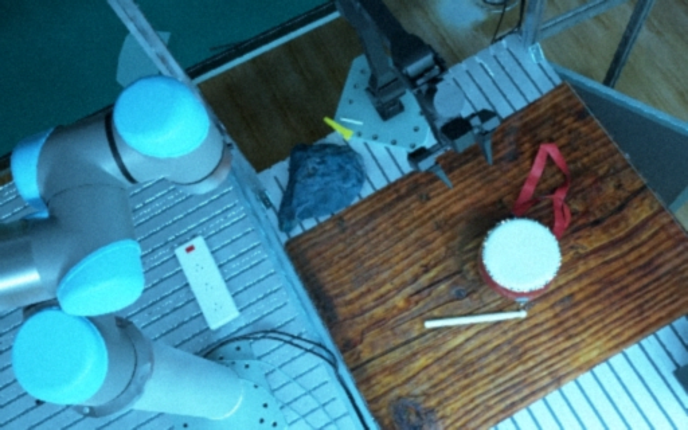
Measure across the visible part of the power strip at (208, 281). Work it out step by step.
True span ≈ 7.4 cm
Opposite edges: (192, 289), (221, 275)
Span in pixels = sqrt((221 - 192)^2 + (289 - 275)^2) = 32 px
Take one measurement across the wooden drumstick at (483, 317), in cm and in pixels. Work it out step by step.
True span ≈ 22.7 cm
Opposite edges: (424, 324), (526, 313)
Span in pixels = sqrt((526 - 424)^2 + (324 - 313)^2) = 103 px
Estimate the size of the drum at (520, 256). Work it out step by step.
True span ≈ 17.7 cm
Opposite edges: (497, 292), (542, 224)
Span in pixels = sqrt((542 - 497)^2 + (292 - 224)^2) = 82 px
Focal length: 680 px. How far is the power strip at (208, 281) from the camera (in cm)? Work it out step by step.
Distance = focal length * true span / span in pixels = 680 * 7.4 / 32 = 157.2 cm
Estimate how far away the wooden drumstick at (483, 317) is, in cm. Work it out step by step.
Distance = focal length * true span / span in pixels = 680 * 22.7 / 103 = 149.9 cm
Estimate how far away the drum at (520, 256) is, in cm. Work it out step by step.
Distance = focal length * true span / span in pixels = 680 * 17.7 / 82 = 146.8 cm
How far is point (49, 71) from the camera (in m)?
1.943
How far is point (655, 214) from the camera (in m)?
1.559
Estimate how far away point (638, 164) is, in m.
1.987
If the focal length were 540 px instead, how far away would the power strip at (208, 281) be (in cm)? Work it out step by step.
Distance = focal length * true span / span in pixels = 540 * 7.4 / 32 = 124.9 cm
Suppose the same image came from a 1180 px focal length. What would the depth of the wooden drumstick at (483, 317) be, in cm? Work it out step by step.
Distance = focal length * true span / span in pixels = 1180 * 22.7 / 103 = 260.1 cm
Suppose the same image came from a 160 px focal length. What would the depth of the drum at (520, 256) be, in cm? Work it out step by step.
Distance = focal length * true span / span in pixels = 160 * 17.7 / 82 = 34.5 cm
